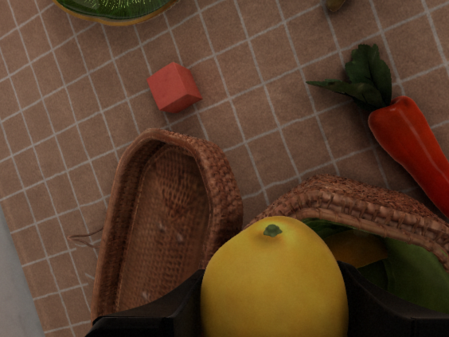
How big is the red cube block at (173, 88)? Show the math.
Actual size ≈ 4.7 cm
Opposite edges: (163, 67), (184, 109)
Size in the image = sqrt((184 - 163)^2 + (109 - 67)^2) = 47 px
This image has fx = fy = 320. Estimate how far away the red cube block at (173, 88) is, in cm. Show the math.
Distance = focal length * actual size / size in the image = 320 * 4.7 / 47 = 32.0 cm
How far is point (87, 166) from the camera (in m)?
0.397
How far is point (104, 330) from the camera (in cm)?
8.5
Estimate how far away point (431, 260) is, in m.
0.205
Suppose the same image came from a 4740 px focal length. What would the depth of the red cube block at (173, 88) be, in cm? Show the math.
Distance = focal length * actual size / size in the image = 4740 * 4.7 / 47 = 474.0 cm
